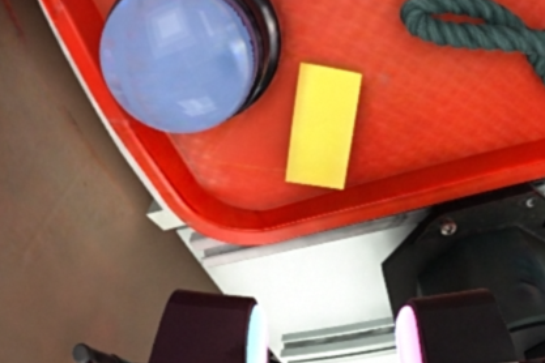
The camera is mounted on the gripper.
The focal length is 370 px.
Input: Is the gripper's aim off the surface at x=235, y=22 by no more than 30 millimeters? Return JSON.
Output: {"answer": false}
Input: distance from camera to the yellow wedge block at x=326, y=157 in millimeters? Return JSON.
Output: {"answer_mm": 187}
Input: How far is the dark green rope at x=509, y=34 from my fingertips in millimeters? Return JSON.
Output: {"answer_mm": 136}
